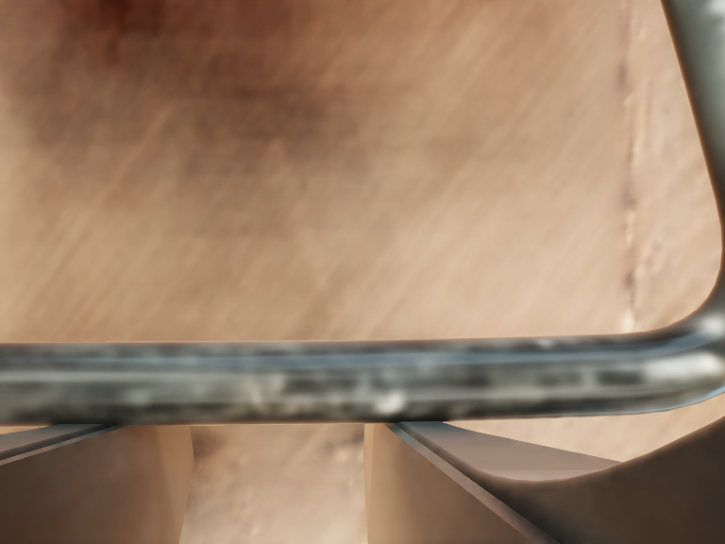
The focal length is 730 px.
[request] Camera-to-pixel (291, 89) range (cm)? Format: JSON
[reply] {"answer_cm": 10.7}
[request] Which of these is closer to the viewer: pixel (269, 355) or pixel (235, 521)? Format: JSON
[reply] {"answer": "pixel (269, 355)"}
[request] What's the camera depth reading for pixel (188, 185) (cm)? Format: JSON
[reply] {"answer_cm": 10.6}
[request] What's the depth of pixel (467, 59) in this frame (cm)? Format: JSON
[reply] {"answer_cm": 10.9}
